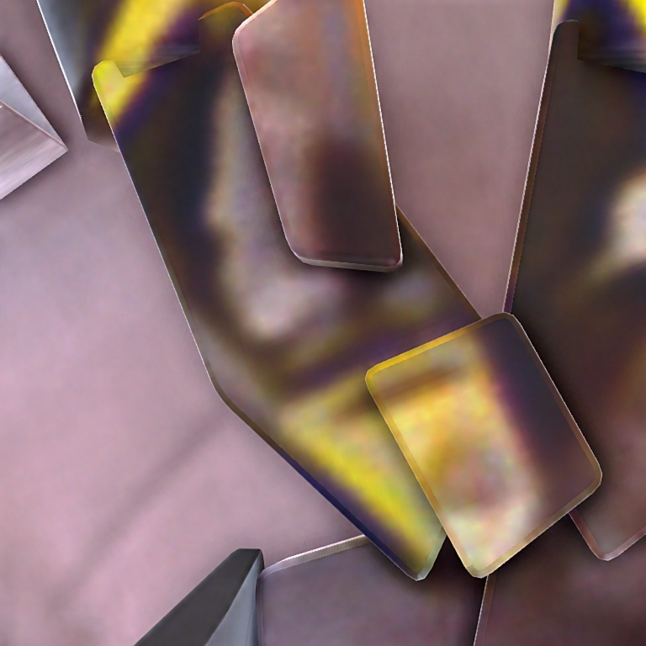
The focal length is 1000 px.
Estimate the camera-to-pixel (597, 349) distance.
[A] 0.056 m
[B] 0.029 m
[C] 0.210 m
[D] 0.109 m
[D]
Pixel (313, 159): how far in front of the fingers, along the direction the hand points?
0.013 m.
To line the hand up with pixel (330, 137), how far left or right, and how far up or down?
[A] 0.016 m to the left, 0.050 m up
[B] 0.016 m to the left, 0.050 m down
[A]
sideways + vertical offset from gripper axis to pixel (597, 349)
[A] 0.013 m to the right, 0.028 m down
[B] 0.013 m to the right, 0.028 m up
[B]
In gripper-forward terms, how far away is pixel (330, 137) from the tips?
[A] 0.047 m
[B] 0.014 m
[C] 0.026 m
[B]
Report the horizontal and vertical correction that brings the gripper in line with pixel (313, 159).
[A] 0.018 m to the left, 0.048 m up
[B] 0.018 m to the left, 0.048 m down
[A]
